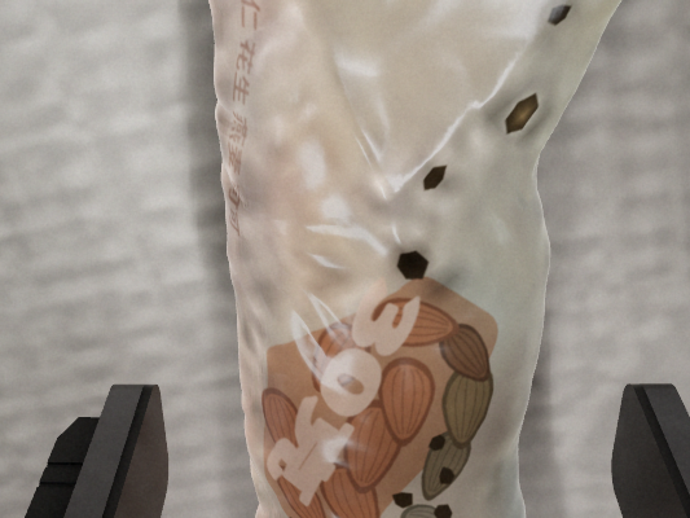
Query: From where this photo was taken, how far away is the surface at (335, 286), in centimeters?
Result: Somewhere near 15 centimeters.
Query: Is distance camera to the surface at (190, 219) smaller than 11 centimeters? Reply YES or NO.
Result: NO.
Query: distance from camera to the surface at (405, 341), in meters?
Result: It's roughly 0.15 meters from the lens.
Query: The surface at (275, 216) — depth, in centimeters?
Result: Depth: 15 centimeters.
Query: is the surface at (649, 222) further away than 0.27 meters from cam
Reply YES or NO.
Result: NO.
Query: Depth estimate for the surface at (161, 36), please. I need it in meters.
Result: The surface at (161, 36) sits about 0.16 meters away.
